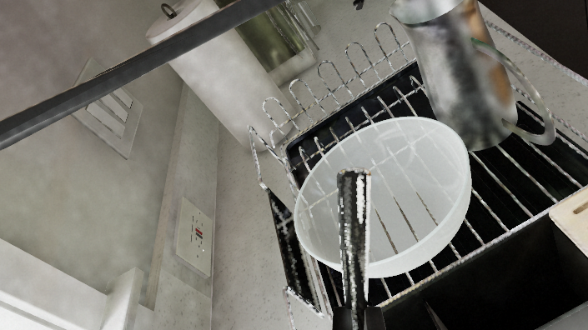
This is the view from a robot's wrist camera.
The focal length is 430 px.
Operator: Does the direction the gripper faces take it within 30 mm of the bowl at (396,147)? Answer yes or no.
Robot: no
Operator: Can you tell me how I should move the hand, sideways, vertically and forward or back, to get to the metal drinkware container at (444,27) in mm?
Robot: right: 85 mm / up: 142 mm / forward: 235 mm
Operator: Along the direction of approach, how far does the bowl at (396,147) lie ahead of the tips in mm?
Robot: 330 mm
